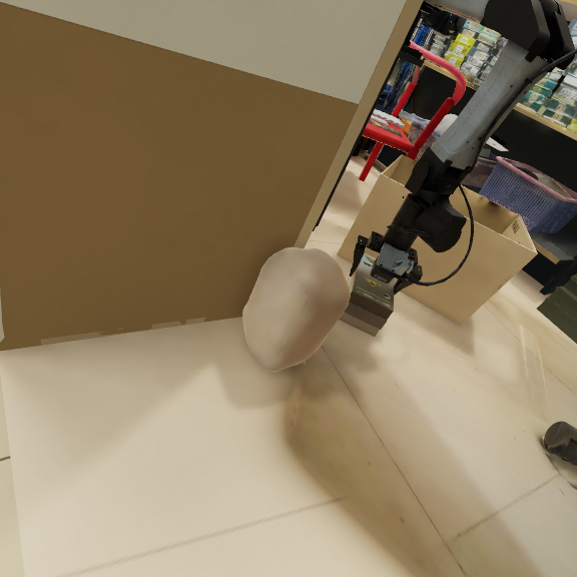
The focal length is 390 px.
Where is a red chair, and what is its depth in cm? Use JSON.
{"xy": [384, 136], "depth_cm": 112.9}
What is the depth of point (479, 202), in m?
1.07
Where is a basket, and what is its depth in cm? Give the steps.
Location: (549, 214)
Edge pixels: (490, 175), (568, 221)
Span in the image = √((568 - 490)² + (221 - 175)²) = 91 px
True span ≈ 31.4 cm
Depth = focal length · true span / span in the image = 390 · 31.4 / 91 = 134.6 cm
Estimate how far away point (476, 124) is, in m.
0.61
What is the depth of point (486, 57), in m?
1.45
